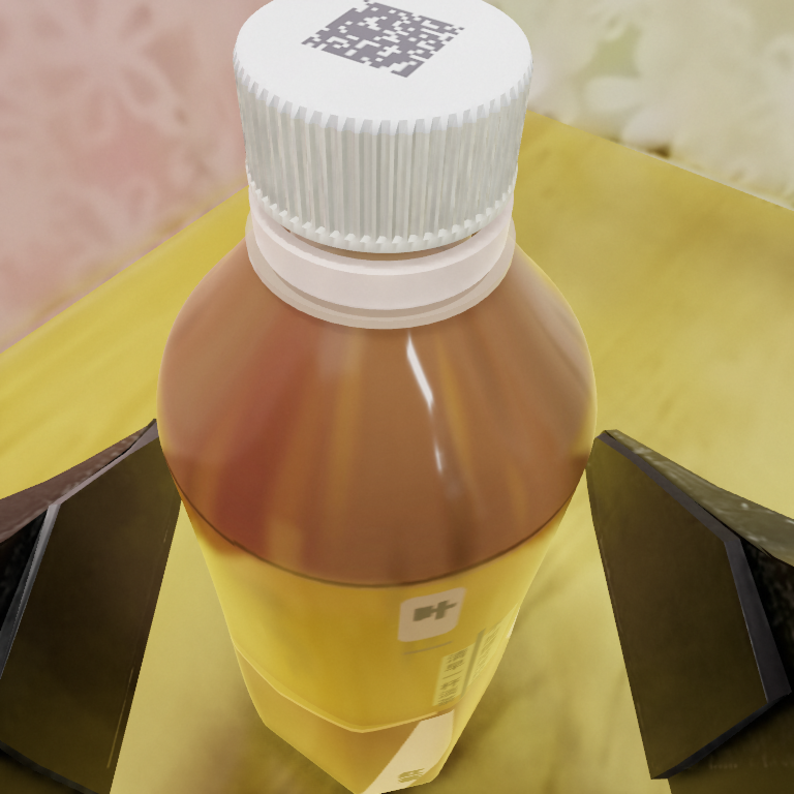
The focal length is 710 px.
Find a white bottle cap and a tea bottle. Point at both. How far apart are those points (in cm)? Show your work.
White bottle cap: at (358, 173), depth ≈ 6.3 cm
Tea bottle: at (293, 443), depth ≈ 8.2 cm
Difference in the image plane ≈ 2.6 cm
Depth difference = 8.2 − 6.3 = 1.9 cm
Distance = √(difference in the image plane² + depth difference²) = √(2.6² + 1.9²) = 3.2 cm
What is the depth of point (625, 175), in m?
0.374
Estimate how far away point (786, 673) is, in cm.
8.4
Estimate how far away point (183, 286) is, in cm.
31.1
